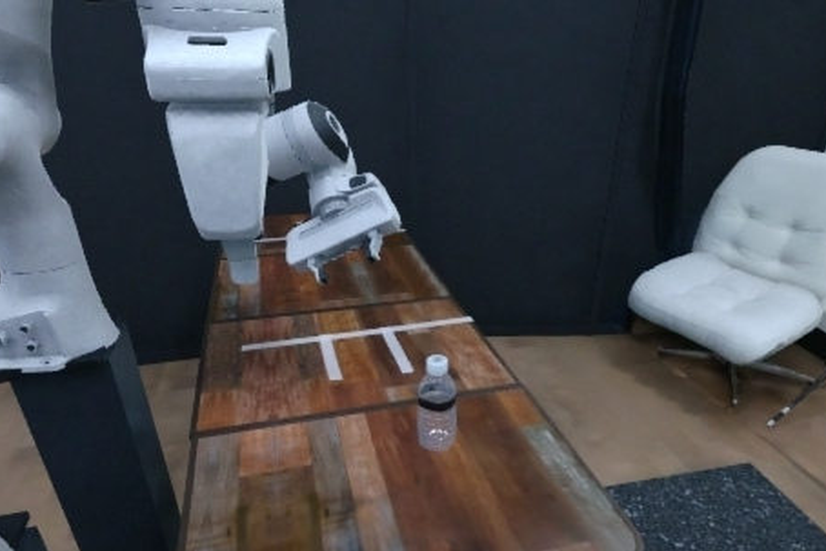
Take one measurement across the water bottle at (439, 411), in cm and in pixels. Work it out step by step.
Actual span ≈ 6.2 cm
Opposite edges: (416, 411), (456, 411)
Span in pixels = 456 - 416 = 40 px
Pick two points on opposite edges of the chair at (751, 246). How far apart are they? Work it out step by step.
Actual span ≈ 86.4 cm
Opposite edges: (713, 361), (785, 147)
Span in pixels = √((785 - 713)² + (361 - 147)²) = 226 px
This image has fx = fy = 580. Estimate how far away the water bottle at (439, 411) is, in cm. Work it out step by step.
Depth = focal length × actual span / span in pixels = 580 × 6.2 / 40 = 89.9 cm
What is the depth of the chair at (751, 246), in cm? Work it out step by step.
Depth = focal length × actual span / span in pixels = 580 × 86.4 / 226 = 221.7 cm
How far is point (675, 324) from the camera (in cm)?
210.8
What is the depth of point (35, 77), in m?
0.776
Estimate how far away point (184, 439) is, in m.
2.079
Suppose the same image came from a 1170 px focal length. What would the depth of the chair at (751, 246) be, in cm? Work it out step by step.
Depth = focal length × actual span / span in pixels = 1170 × 86.4 / 226 = 447.3 cm
